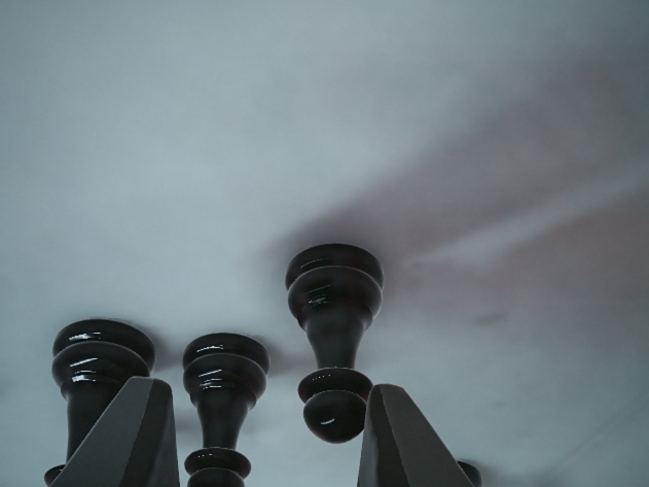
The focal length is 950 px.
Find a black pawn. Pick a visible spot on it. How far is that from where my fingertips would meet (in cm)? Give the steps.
Where the fingertips would meet: pixel (265, 431), depth ≈ 10.3 cm
Black pawn: pixel (353, 292), depth ≈ 11.1 cm
Ahead = object depth - fingertip depth = 11.1 - 10.3 = 0.8 cm
Right of the fingertips ≈ 1.0 cm
Down from the fingertips ≈ -1.5 cm
Distance = sqrt(ahead^2 + right^2 + down^2) = sqrt(0.8^2 + 1.0^2 + (-1.5)^2) = 2.0 cm
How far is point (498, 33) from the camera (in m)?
0.090
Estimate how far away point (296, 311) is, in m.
0.115
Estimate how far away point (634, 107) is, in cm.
9.7
